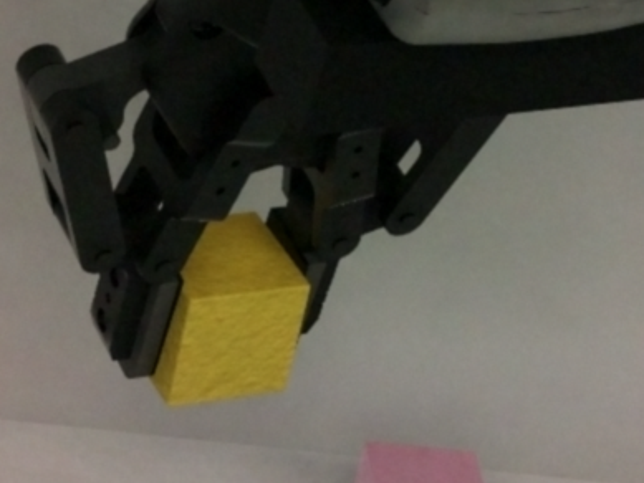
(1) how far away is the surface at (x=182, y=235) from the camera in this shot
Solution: Around 769 mm
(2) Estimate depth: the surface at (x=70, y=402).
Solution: Around 956 mm
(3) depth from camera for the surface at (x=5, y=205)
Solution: Around 913 mm
